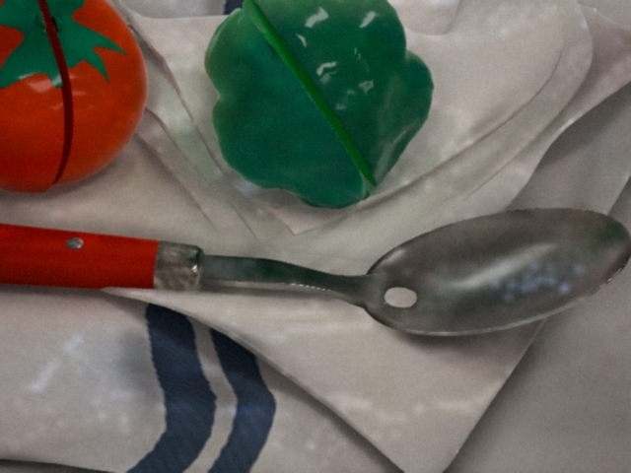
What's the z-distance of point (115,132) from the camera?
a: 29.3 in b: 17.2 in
b
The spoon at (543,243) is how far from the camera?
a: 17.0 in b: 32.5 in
a
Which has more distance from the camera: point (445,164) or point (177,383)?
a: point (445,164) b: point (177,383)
a
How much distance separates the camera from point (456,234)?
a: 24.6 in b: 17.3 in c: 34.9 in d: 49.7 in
b
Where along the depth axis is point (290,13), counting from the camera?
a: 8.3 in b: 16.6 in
b
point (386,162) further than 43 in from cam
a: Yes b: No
b
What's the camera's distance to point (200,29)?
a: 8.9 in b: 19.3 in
b
